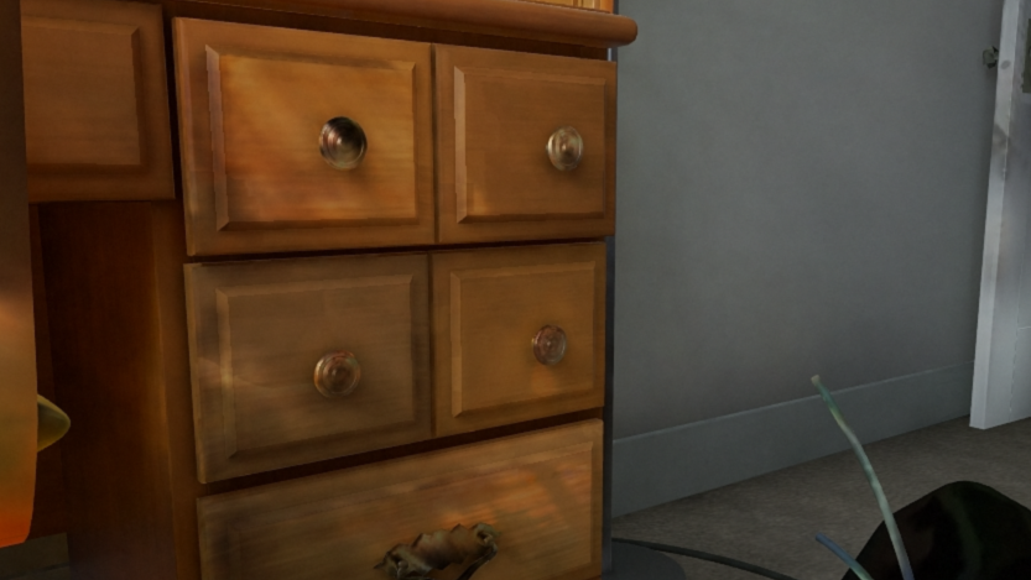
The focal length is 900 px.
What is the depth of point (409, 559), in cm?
67.6
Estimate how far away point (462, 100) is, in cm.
64.3
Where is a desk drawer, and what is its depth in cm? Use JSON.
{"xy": [290, 120], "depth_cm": 56.9}
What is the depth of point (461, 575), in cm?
69.0
